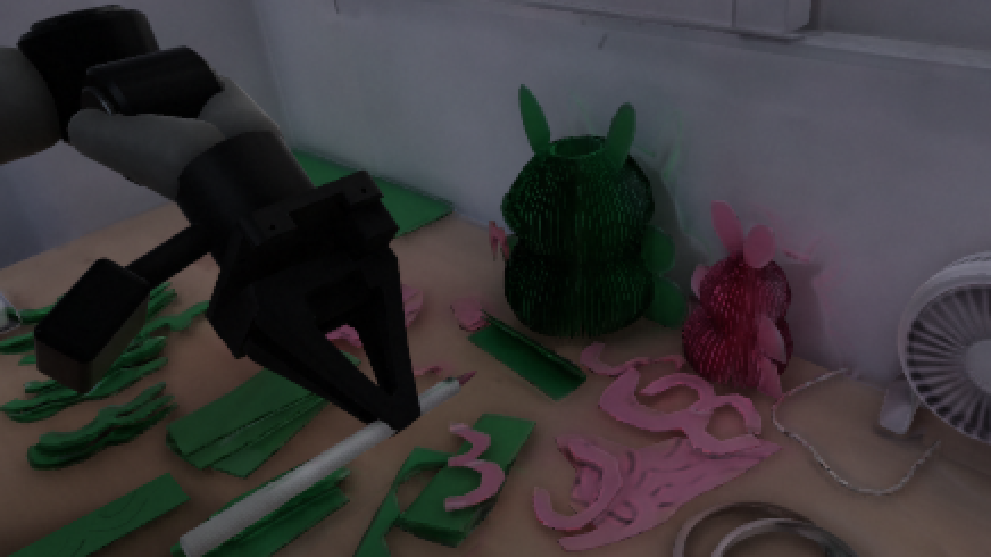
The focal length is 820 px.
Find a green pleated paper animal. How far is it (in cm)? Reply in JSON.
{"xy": [596, 264], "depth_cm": 60.9}
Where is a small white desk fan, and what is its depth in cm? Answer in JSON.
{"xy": [976, 371], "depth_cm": 46.0}
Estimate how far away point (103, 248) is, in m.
0.846
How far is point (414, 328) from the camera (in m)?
0.669
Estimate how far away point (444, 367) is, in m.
0.620
